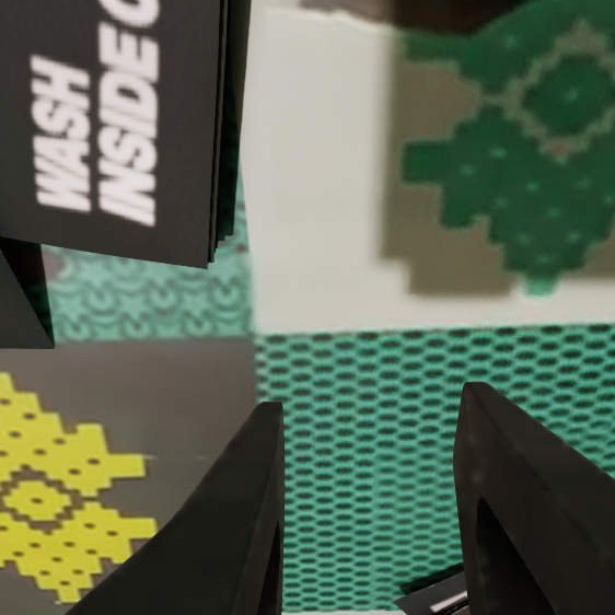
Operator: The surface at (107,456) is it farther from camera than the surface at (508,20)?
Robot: yes
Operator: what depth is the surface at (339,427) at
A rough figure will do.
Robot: 7 inches
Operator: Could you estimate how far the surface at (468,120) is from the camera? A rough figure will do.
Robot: 5 inches
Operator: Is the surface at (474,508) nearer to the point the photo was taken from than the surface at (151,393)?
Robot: yes
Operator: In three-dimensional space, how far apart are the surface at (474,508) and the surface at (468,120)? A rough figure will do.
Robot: 3 inches
